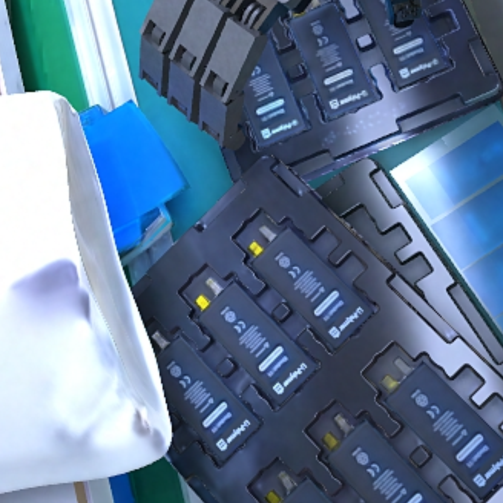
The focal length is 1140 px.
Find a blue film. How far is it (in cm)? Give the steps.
Location: (451, 180)
Endpoints: (452, 149), (478, 189)
Size in pixels = sqrt((478 - 452)**2 + (189 - 149)**2) = 48 px
Actual size ~ 3.9 cm
Distance from the camera = focal length * actual size / size in pixels = 1140 * 3.9 / 48 = 92.6 cm
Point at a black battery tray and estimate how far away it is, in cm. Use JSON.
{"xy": [164, 282], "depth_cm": 93.3}
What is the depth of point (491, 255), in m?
0.894
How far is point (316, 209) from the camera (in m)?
0.909
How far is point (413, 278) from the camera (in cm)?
89.8
